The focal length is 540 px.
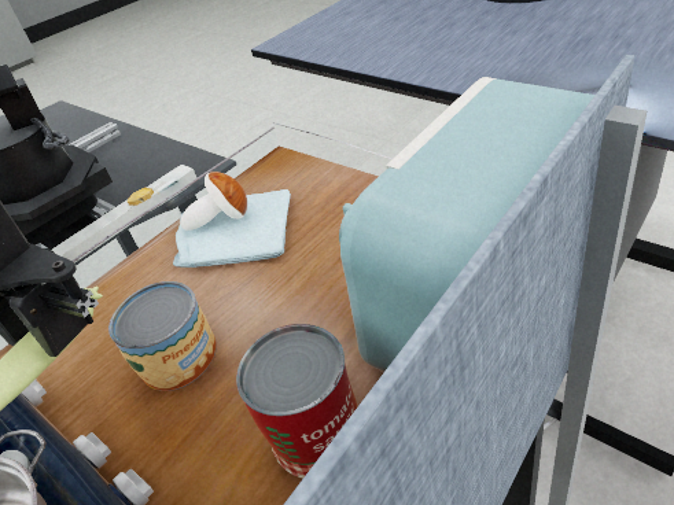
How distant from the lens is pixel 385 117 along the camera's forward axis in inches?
83.48

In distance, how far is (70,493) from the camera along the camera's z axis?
0.350 metres

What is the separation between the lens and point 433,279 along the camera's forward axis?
11.65 inches

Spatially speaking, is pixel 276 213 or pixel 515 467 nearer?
pixel 515 467

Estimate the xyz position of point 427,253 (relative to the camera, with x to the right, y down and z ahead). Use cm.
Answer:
(5.1, 0.0, 29.6)

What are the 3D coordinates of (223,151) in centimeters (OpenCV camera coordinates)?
(-44.8, -40.5, 213.6)

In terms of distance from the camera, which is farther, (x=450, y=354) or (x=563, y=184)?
(x=563, y=184)

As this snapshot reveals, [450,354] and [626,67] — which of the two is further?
[626,67]

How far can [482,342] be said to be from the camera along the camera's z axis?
263 mm

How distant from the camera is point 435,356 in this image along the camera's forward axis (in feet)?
0.716

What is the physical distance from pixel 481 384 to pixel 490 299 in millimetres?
56

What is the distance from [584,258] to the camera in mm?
406

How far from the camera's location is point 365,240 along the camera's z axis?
0.320m

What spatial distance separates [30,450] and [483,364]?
0.301 metres

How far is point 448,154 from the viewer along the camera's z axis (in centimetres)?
34.6

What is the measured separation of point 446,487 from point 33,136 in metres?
0.575

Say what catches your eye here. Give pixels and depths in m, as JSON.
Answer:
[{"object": "light blue folded cloth", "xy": [212, 242], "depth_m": 0.566}]

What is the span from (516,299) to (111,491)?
0.271 m
